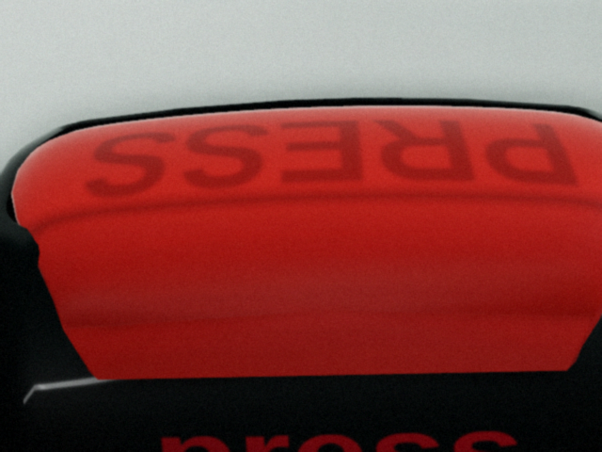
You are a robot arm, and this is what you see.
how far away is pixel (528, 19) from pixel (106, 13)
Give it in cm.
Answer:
I'd say 4.1 cm.
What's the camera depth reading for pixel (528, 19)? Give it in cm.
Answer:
Depth: 6.8 cm.
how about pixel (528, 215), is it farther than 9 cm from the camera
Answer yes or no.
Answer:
No.
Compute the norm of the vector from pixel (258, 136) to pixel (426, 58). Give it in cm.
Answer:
Approximately 2.7 cm.
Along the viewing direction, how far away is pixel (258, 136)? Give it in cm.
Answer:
That's 5.0 cm.
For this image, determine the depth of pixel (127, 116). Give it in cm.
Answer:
Pixel (127, 116) sits about 6.4 cm away.
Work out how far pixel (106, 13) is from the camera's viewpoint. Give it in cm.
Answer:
That's 6.9 cm.
